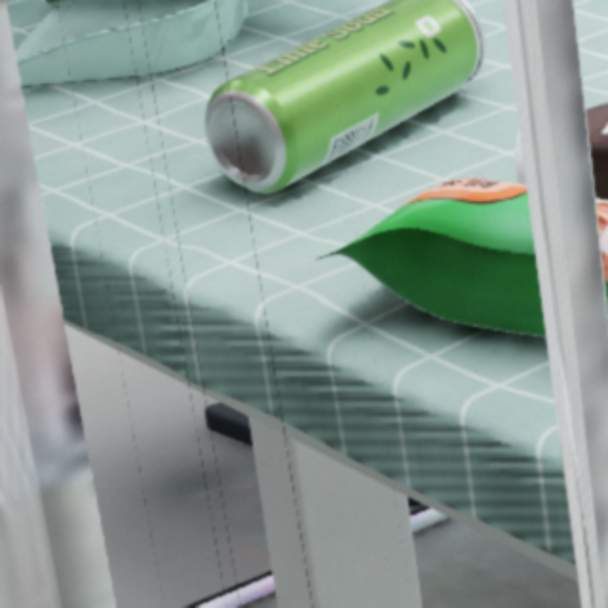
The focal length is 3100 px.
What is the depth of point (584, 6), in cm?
163.2
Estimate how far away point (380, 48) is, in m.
1.449
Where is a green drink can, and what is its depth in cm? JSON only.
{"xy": [411, 57], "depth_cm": 146.0}
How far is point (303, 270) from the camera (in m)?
1.327
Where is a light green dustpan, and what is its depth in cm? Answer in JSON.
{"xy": [168, 2], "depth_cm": 170.2}
